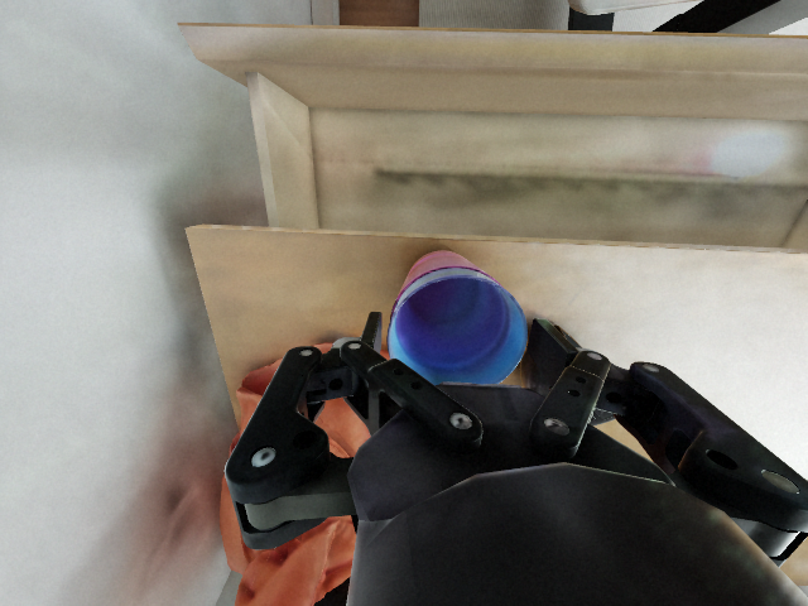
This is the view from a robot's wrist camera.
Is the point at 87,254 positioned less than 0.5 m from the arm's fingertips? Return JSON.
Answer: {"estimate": true}
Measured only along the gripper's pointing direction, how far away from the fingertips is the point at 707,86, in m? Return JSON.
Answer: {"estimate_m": 0.168}
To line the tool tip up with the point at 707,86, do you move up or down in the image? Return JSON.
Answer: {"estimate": "up"}
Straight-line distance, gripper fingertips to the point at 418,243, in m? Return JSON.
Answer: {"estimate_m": 0.088}
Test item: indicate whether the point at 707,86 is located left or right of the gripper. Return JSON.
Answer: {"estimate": "right"}
